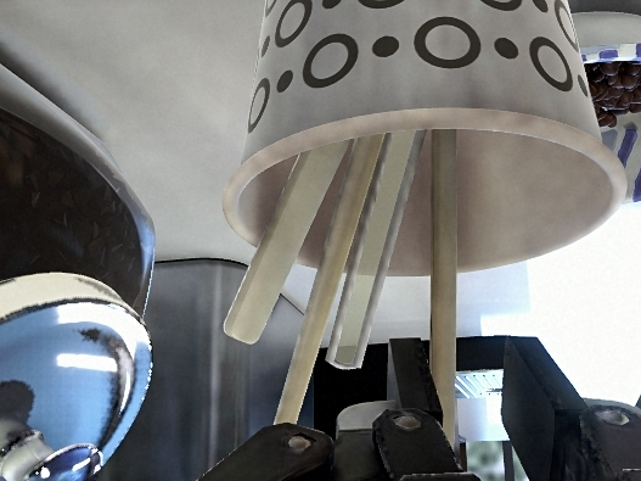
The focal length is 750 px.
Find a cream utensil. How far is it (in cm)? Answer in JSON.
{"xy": [363, 266], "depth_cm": 20.7}
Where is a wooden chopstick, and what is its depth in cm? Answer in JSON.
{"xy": [445, 287], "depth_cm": 20.7}
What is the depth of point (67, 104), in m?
0.343
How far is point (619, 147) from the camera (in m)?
0.361
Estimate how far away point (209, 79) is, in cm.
32.5
